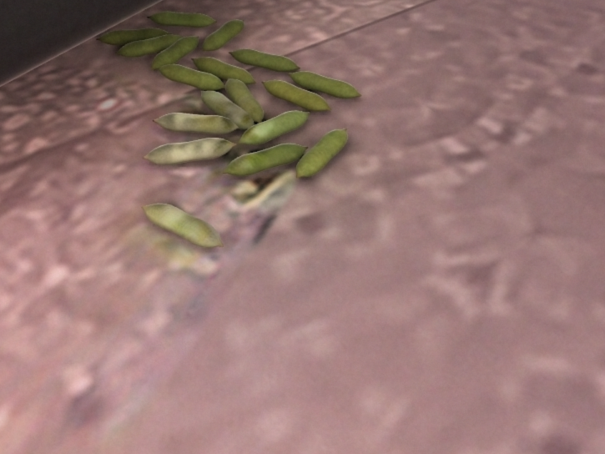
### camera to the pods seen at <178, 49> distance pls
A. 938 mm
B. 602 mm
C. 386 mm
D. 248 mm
C.

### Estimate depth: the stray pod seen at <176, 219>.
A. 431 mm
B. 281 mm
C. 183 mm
B.

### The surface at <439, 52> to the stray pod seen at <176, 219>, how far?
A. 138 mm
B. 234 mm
B.

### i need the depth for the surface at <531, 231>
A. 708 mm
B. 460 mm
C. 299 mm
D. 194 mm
C.

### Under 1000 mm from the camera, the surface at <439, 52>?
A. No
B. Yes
B.

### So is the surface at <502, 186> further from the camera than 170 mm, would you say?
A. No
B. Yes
B.

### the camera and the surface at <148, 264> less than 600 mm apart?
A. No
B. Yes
B.

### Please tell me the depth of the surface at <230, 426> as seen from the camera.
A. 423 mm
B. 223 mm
B.

